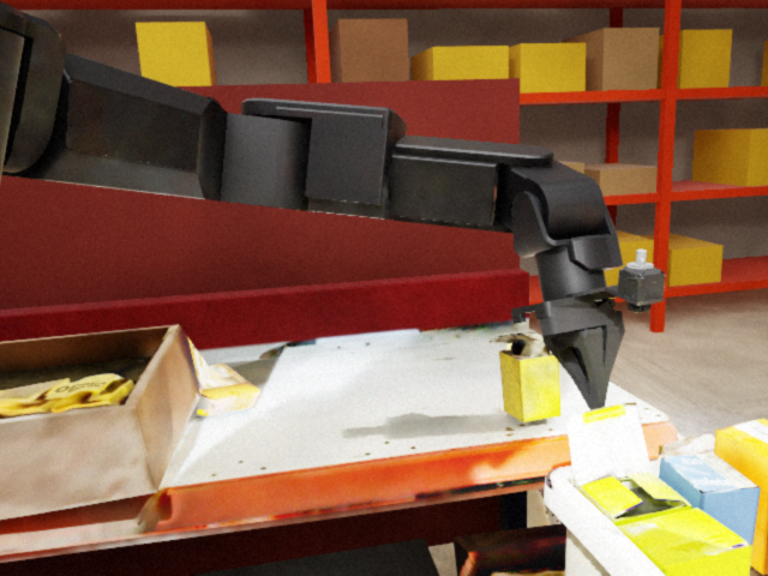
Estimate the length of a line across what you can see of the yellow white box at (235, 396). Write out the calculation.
Real span ≈ 7.0 cm
Edge pixels: (205, 386), (254, 403)
Apparent span = √((254 − 205)² + (403 − 386)²) = 52 px
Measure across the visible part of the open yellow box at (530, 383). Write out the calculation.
Real span ≈ 10.4 cm
Edge pixels: (520, 332), (538, 419)
Apparent span = √((538 − 520)² + (419 − 332)²) = 89 px
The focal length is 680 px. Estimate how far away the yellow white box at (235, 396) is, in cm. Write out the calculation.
Depth = focal length × real span ÷ apparent span = 680 × 7.0 ÷ 52 = 91.5 cm
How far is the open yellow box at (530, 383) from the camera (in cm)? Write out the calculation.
Depth = focal length × real span ÷ apparent span = 680 × 10.4 ÷ 89 = 79.5 cm
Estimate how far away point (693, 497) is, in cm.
53.1
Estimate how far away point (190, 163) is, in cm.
52.9
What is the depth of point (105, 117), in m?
0.451
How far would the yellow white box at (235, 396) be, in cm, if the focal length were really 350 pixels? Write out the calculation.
Depth = focal length × real span ÷ apparent span = 350 × 7.0 ÷ 52 = 47.1 cm
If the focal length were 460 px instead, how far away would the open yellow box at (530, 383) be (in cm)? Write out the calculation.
Depth = focal length × real span ÷ apparent span = 460 × 10.4 ÷ 89 = 53.8 cm
